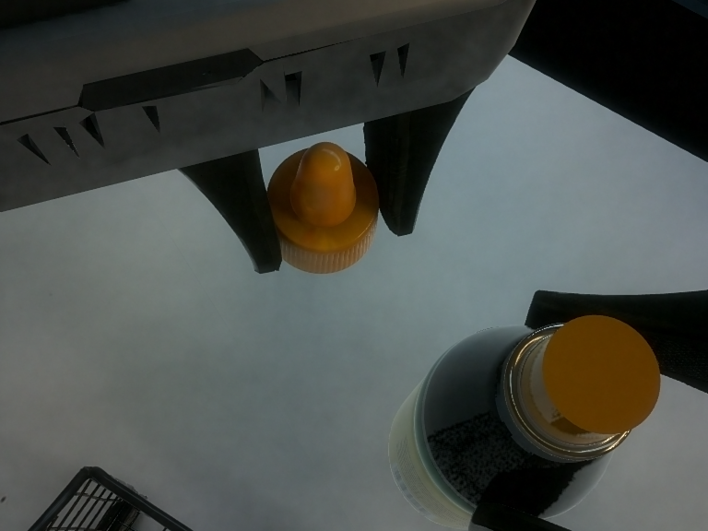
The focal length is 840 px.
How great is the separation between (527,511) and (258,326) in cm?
21.6

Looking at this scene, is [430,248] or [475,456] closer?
[475,456]

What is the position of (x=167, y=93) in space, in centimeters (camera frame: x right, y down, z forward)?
(-1.8, -1.7, 8.2)

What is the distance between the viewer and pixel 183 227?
1.396 feet

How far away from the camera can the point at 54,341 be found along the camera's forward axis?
15.81 inches

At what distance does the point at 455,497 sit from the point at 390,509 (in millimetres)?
165

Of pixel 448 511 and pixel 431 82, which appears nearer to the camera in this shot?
pixel 431 82

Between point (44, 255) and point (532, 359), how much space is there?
302 mm

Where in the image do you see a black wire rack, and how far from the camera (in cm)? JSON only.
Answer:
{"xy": [130, 516], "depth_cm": 37.3}

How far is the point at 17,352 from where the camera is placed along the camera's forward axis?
0.40m

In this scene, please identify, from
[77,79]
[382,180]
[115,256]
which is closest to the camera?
[77,79]

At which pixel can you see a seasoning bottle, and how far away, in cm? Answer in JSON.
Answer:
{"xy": [485, 400], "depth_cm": 20.2}

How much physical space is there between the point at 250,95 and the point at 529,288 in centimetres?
35.8

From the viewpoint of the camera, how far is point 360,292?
421 millimetres

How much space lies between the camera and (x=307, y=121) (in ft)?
0.32

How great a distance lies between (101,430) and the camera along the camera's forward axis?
1.278 feet

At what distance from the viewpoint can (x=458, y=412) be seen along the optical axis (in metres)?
0.21

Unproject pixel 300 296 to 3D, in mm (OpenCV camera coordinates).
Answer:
(-27, 15, 418)

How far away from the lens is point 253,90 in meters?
0.09
